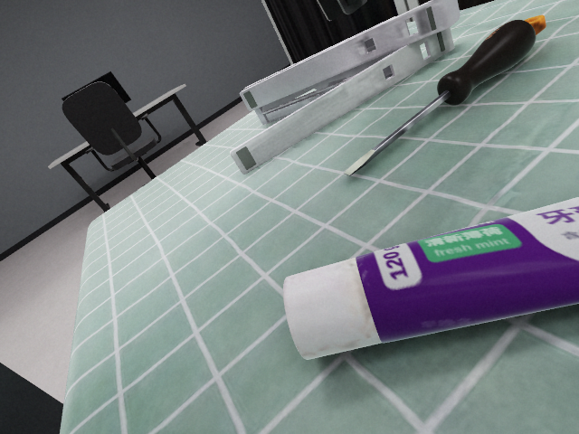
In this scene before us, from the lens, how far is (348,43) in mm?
370

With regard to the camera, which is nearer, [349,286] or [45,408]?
[349,286]

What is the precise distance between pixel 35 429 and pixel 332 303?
0.34 meters

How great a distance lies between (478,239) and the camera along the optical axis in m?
0.12

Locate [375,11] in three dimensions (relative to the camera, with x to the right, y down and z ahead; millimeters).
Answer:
(192, -457, 752)

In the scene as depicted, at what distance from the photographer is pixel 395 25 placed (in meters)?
0.34

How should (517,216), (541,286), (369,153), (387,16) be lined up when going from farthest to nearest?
(387,16)
(369,153)
(517,216)
(541,286)

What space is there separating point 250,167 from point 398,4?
57.0 centimetres

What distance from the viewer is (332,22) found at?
0.89 m

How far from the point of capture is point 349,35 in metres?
0.86

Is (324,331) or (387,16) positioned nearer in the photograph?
(324,331)

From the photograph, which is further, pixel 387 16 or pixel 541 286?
pixel 387 16

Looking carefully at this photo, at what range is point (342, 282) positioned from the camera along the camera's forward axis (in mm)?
117

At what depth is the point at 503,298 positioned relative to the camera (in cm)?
10.3

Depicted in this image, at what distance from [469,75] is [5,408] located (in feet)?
1.50

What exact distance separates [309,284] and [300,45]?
1.10 metres

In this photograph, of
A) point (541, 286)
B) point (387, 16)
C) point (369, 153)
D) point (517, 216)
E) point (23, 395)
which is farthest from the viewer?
point (387, 16)

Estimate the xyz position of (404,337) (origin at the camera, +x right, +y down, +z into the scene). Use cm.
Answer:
(3.9, 4.1, 11.6)

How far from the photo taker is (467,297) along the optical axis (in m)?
0.10

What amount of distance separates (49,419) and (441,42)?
54.3 cm

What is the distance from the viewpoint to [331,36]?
0.92 meters

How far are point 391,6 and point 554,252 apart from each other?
77.2 centimetres

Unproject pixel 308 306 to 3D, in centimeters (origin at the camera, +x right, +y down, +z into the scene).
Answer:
(0.6, 3.1, 11.7)
